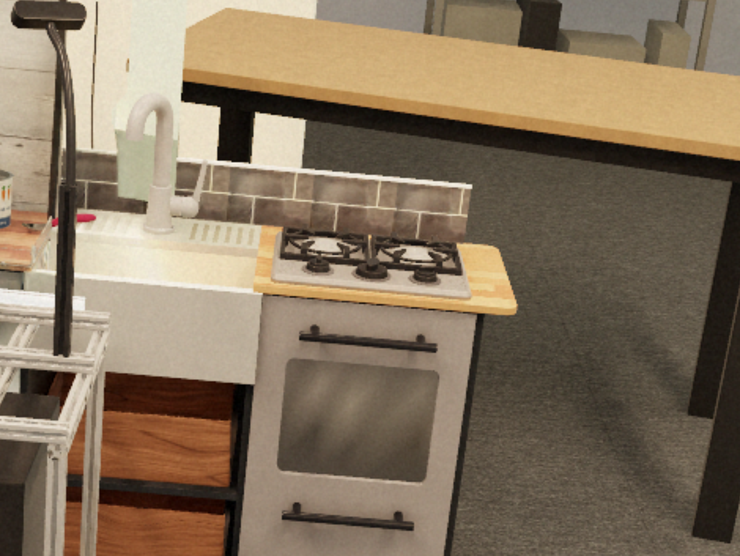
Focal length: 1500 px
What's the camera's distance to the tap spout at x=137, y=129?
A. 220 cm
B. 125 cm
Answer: A.
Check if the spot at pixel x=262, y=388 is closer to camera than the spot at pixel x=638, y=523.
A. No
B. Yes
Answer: B.
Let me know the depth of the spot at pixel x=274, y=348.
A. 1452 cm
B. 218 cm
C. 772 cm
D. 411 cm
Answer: B.
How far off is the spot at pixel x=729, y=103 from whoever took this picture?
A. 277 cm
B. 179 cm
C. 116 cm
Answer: A.
